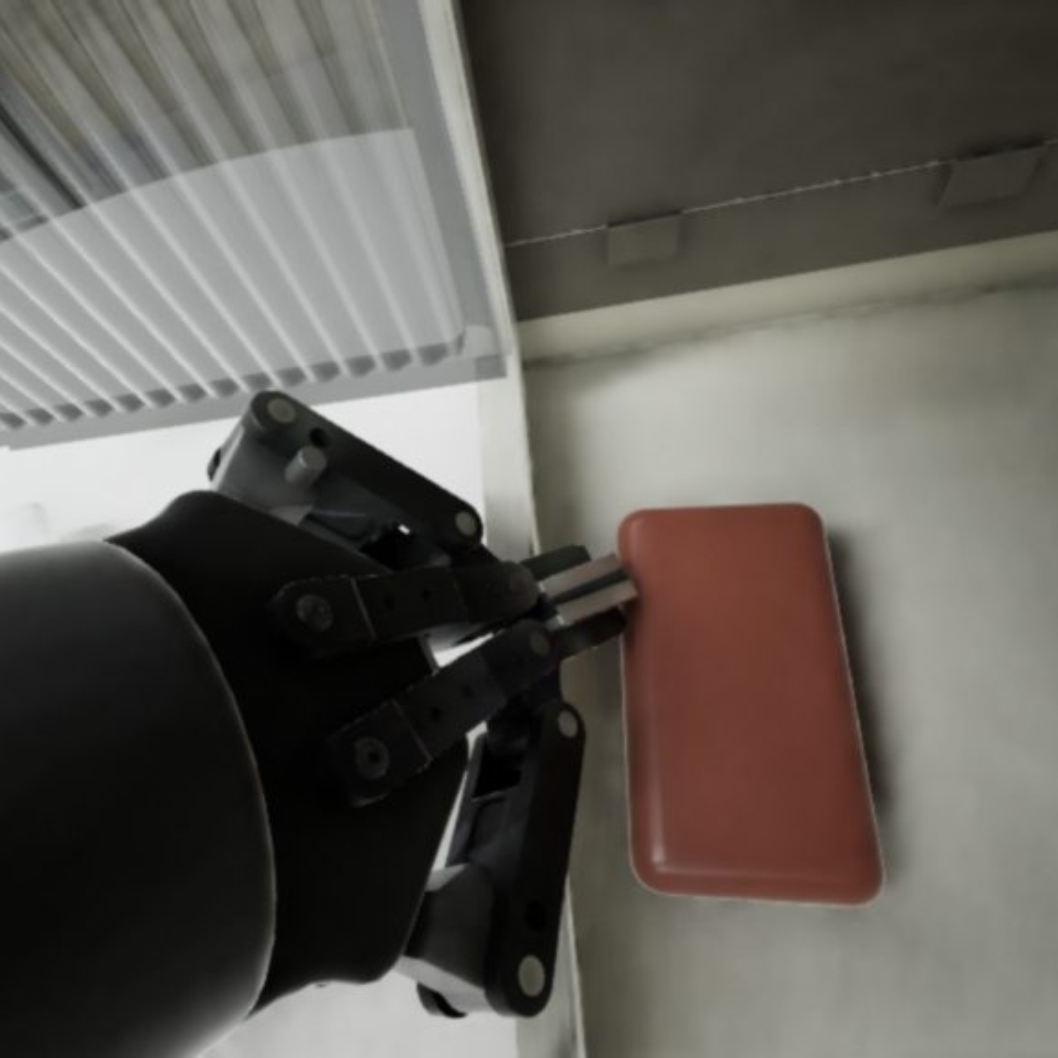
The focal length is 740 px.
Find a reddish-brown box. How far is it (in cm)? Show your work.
Location: (735, 755)
Endpoints: (740, 505), (758, 901)
Apparent size = sqrt((758 - 740)**2 + (901 - 505)**2) = 396 px
Physical size ~ 9.6 cm
Distance from the camera = focal length * physical size / apparent size = 740 * 9.6 / 396 = 17.9 cm
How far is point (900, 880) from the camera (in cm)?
18.7
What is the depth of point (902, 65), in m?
0.18
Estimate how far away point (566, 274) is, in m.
0.24
